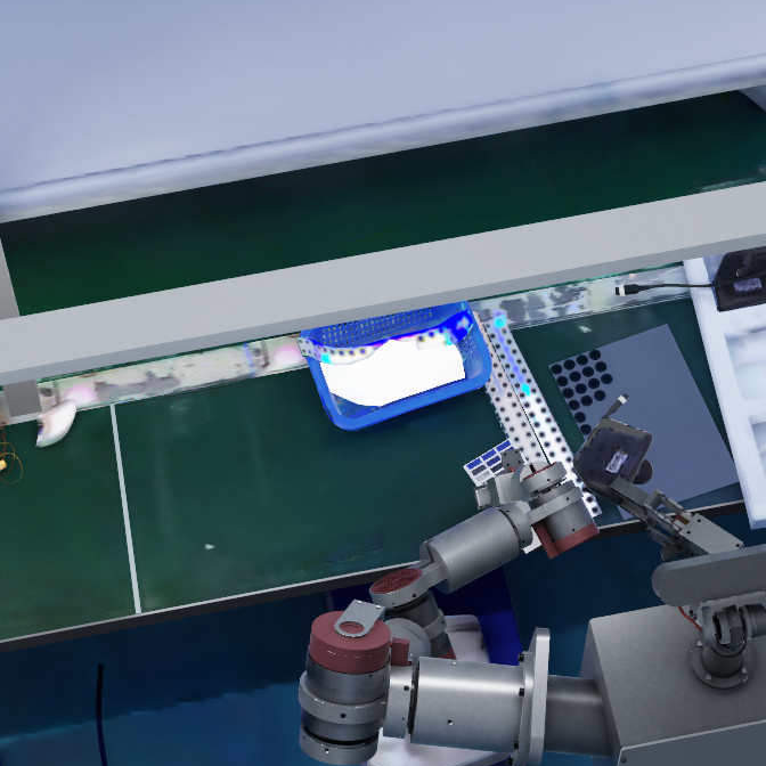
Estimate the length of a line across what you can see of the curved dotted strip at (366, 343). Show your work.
Physical size ≈ 24.8 cm
Endpoints: (302, 354), (471, 326)
Apparent size = √((471 - 302)² + (354 - 326)²) = 171 px
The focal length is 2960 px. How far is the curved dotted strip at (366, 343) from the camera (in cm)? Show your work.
Depth = focal length × physical size / apparent size = 2960 × 24.8 / 171 = 429.3 cm
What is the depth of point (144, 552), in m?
4.206
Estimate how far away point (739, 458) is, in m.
4.187
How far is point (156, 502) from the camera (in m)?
4.239
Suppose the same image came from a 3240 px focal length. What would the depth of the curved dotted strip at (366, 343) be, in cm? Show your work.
Depth = focal length × physical size / apparent size = 3240 × 24.8 / 171 = 469.9 cm
